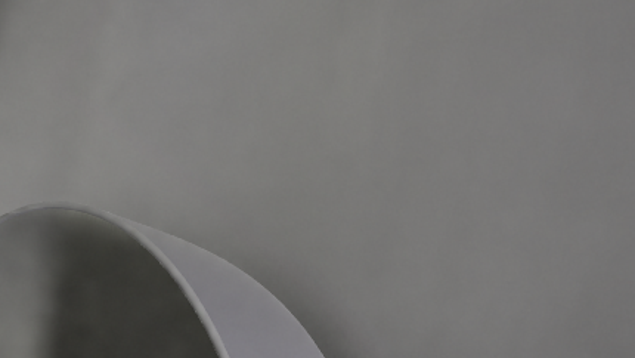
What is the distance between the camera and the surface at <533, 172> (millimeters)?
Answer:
~194mm
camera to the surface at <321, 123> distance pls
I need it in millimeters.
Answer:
~238mm
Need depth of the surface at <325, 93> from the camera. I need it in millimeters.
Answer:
~239mm
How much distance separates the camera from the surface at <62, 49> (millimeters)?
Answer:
~333mm
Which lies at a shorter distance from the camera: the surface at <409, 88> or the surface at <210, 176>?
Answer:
the surface at <409, 88>
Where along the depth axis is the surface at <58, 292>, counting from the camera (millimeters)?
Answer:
~253mm
